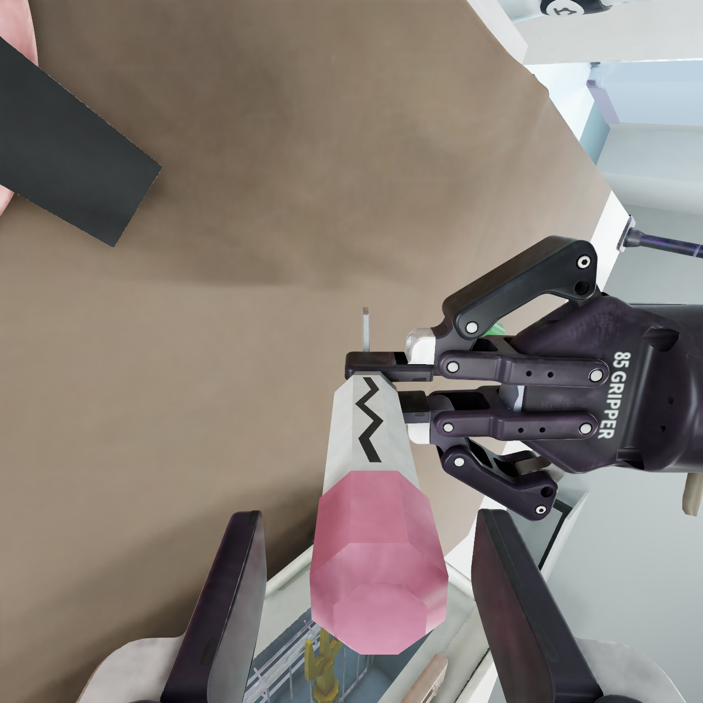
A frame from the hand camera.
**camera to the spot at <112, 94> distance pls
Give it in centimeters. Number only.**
19.1

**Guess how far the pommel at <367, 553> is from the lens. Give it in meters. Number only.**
0.082

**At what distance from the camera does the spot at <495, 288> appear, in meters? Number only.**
0.167

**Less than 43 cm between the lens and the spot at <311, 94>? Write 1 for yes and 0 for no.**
1

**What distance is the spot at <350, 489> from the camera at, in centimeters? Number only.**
10.0

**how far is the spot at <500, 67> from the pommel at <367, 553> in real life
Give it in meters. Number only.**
0.443

